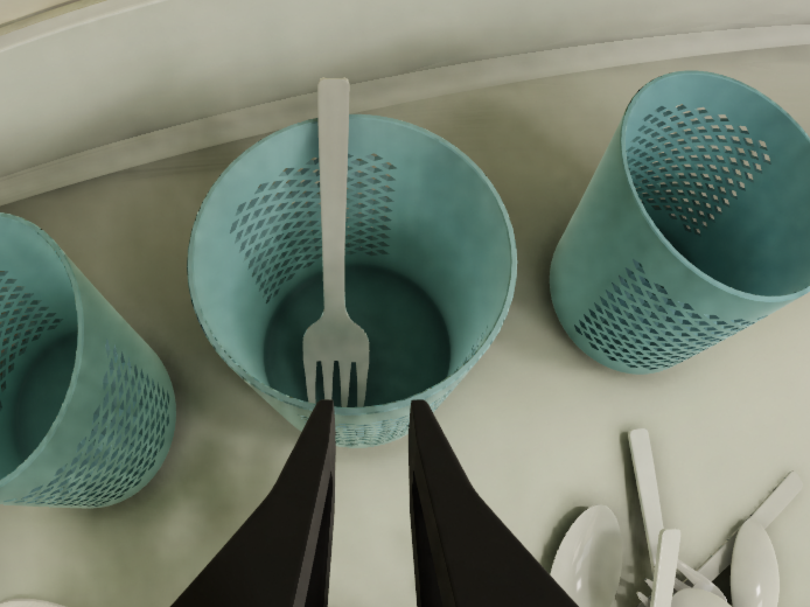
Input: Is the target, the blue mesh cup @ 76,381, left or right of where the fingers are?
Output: That's left.
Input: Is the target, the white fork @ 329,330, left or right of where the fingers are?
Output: That's left.
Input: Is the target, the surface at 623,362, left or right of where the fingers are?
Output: That's right.
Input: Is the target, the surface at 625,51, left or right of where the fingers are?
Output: That's right.
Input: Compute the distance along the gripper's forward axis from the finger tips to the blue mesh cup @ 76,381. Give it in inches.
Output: The blue mesh cup @ 76,381: 0.7in.
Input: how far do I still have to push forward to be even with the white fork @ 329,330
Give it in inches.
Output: 3.3in forward.
